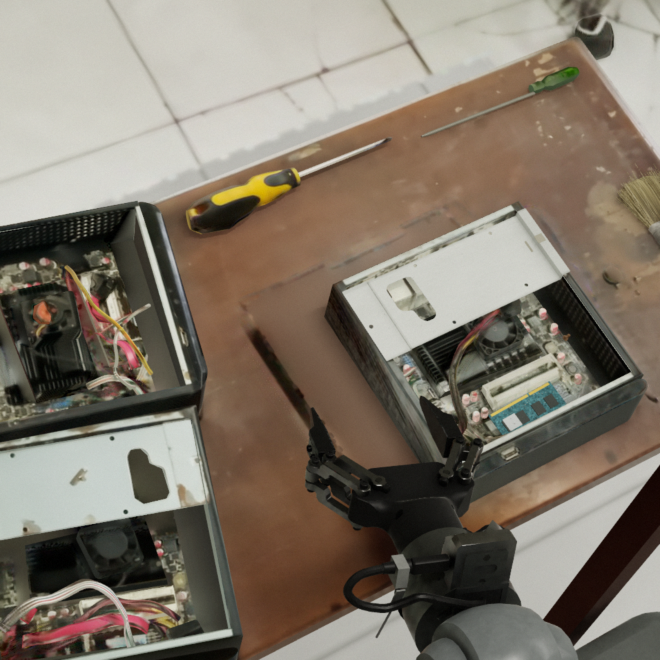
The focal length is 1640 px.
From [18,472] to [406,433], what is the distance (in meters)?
0.332

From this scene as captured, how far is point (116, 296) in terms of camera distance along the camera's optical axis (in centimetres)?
142.4

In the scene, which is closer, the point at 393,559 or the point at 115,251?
the point at 393,559

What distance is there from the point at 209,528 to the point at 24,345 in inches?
8.63

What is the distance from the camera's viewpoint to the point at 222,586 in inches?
51.95

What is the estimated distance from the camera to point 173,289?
54.94 inches

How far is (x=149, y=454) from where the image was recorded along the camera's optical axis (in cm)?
131.5

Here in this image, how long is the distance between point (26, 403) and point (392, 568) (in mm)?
452

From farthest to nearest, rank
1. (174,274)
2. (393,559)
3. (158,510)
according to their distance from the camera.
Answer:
(174,274) > (158,510) > (393,559)

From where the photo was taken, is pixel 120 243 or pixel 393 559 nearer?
pixel 393 559

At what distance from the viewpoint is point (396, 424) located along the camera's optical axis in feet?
4.665

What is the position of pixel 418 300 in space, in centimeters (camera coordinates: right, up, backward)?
(7.9, 2.7, -145.9)

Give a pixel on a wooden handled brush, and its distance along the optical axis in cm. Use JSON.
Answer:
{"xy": [643, 189], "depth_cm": 156.5}

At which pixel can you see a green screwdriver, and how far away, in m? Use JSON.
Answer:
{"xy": [559, 77], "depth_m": 1.620}

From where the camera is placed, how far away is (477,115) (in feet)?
5.229

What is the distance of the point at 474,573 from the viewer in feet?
3.465

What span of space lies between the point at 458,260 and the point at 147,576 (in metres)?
0.390

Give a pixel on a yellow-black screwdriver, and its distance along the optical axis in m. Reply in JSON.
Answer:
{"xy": [216, 207], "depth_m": 1.470}

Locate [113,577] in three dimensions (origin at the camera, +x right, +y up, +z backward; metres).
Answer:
(-0.171, -0.195, -1.294)

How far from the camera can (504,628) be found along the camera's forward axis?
1.015m
